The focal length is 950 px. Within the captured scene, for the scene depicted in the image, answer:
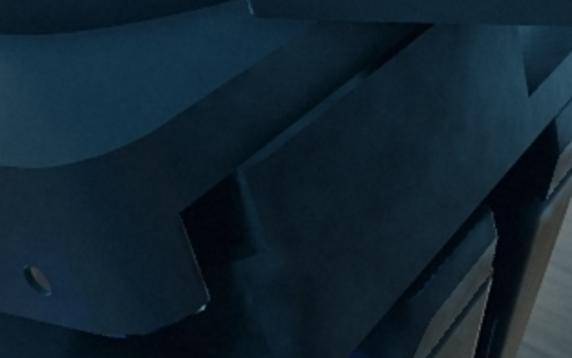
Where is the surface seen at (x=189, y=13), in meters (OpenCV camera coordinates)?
(-0.008, -0.014, 0.084)

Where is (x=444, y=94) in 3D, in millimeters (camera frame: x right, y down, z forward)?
(14, -8, 85)

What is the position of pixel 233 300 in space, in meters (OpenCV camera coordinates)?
(-0.004, 0.009, 0.069)

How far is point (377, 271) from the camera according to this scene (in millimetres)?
79

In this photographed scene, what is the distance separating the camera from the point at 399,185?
80 millimetres

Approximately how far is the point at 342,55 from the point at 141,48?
0.016 meters

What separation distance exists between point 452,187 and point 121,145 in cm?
3.8

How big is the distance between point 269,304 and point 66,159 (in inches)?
0.75

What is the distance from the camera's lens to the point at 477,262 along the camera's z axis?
0.093 m

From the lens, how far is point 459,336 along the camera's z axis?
9.9 centimetres

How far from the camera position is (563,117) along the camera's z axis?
10.8cm

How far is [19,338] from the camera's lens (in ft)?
0.276

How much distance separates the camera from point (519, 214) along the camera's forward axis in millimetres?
110

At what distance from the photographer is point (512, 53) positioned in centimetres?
9.6

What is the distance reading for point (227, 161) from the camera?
65mm

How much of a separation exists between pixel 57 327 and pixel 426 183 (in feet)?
0.114
